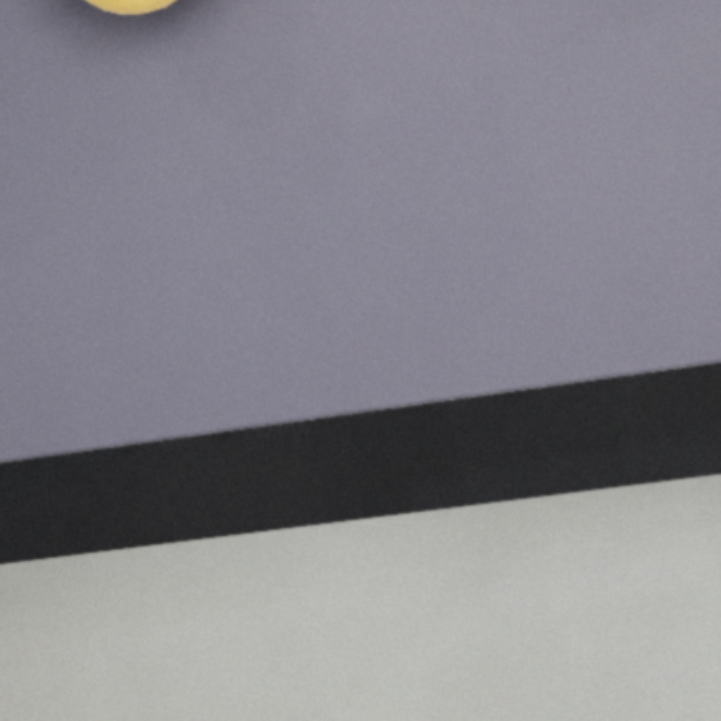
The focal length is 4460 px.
the spot at (x=326, y=319) observed depth: 64.4 cm
closest between the spot at (x=664, y=438) and the spot at (x=463, y=111): the spot at (x=463, y=111)
the spot at (x=200, y=412) vs the spot at (x=707, y=470) closest: the spot at (x=200, y=412)
line length the spot at (x=707, y=470) to the spot at (x=326, y=319): 76.6 cm
spatial distance the spot at (x=200, y=412) to the spot at (x=406, y=327): 3.5 cm
the spot at (x=185, y=357) depth estimate: 65.2 cm
the spot at (x=406, y=327) camera depth: 64.0 cm
